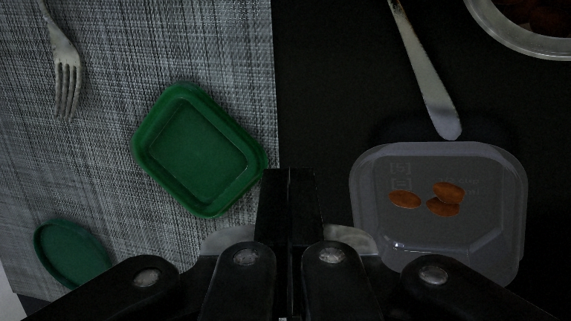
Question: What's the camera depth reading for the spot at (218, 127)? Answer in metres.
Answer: 0.297 meters

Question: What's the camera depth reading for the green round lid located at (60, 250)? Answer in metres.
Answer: 0.435 meters

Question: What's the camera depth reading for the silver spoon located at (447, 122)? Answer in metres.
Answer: 0.247 meters

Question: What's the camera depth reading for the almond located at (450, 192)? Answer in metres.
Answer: 0.260 meters

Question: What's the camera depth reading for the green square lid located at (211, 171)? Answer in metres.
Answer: 0.321 meters

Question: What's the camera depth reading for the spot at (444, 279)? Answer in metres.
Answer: 0.081 meters

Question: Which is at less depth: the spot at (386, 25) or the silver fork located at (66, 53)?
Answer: the spot at (386, 25)

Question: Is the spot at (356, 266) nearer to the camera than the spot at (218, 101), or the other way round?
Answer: the spot at (356, 266)

